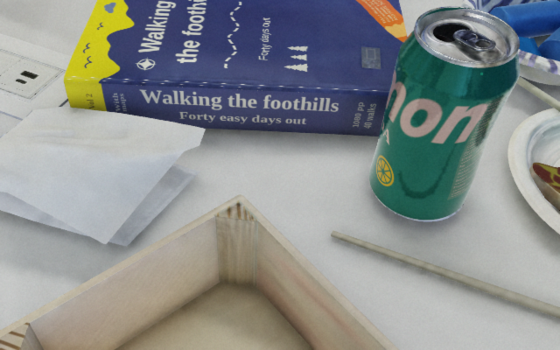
**Question:** Quick one: depth of the wooden stick @ (534, 89)?
**Answer:** 434 mm.

**Question:** How far from the camera would you say pixel (58, 159) is?
**Answer:** 322 mm.

**Question:** distance camera pixel (472, 154)
**Answer:** 324 mm.

**Question:** Compute the depth of pixel (168, 114) in camera coordinates.
**Answer:** 399 mm.

**Question:** Depth of pixel (238, 53) from the viewer?
**Answer:** 404 mm.

**Question:** distance from camera to the white tissue @ (91, 192)?
**Answer:** 321 mm.

**Question:** If I drew a straight line from the wooden stick @ (534, 89) to the green soda can @ (451, 120), how long would it be?
**Answer:** 179 mm.

